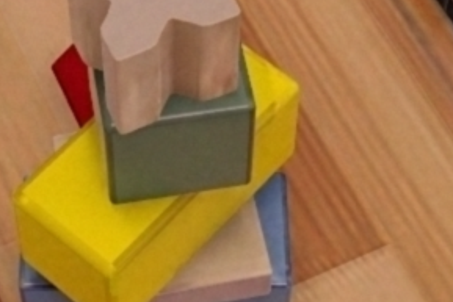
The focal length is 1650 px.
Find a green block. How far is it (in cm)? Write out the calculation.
Pixel: (213, 143)
Opposite edges: (98, 138), (255, 111)
Size in pixels = √((255 - 98)² + (138 - 111)²) = 159 px
Actual size ≈ 3.0 cm
Distance from the camera = focal length · actual size / size in pixels = 1650 · 3.0 / 159 = 31.1 cm
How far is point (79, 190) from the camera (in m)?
0.332
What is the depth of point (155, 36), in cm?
28.6
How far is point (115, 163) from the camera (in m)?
0.315
